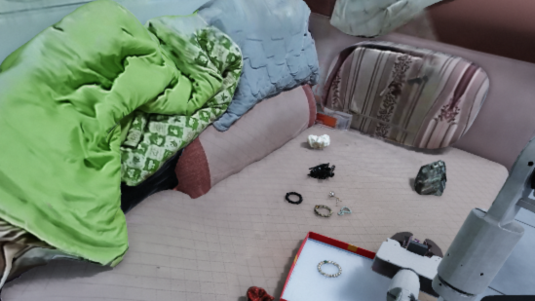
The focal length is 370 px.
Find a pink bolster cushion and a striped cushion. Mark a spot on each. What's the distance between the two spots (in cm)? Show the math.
Pink bolster cushion: at (212, 159), depth ≈ 120.4 cm
Striped cushion: at (395, 98), depth ≈ 149.6 cm
Difference in the image plane ≈ 78.4 cm
Depth difference = 149.6 - 120.4 = 29.2 cm
Distance = √(difference in the image plane² + depth difference²) = √(78.4² + 29.2²) = 83.7 cm
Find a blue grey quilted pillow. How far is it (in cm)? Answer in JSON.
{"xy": [291, 56], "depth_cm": 140.2}
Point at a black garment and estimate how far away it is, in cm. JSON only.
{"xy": [160, 182], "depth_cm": 113.2}
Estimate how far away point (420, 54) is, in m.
1.441
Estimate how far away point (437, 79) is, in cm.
139.7
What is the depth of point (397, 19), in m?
1.488
